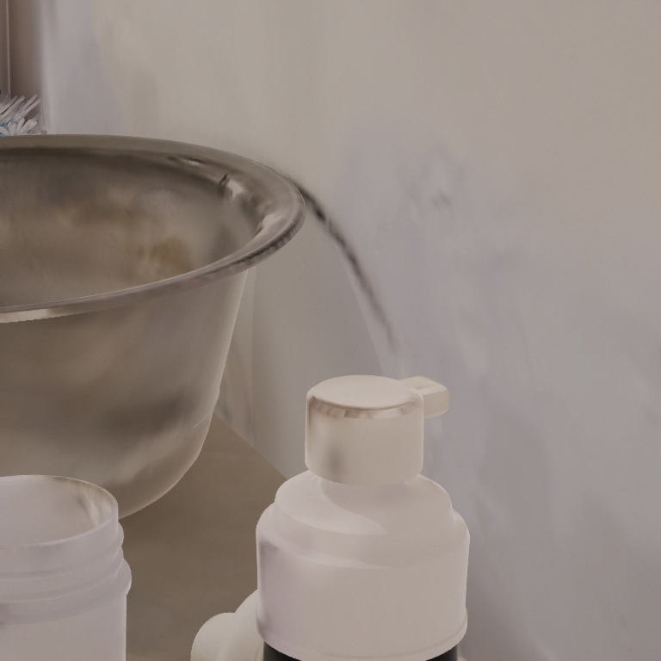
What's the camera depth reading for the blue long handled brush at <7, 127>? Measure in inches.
47.2
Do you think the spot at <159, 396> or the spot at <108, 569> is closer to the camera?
spot at <108, 569>
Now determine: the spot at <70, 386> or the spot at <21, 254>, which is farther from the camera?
spot at <21, 254>
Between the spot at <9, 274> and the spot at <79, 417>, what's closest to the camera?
spot at <79, 417>
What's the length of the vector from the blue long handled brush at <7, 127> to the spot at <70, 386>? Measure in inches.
19.8
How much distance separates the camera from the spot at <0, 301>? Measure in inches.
34.8
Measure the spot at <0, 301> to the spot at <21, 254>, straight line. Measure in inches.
0.8
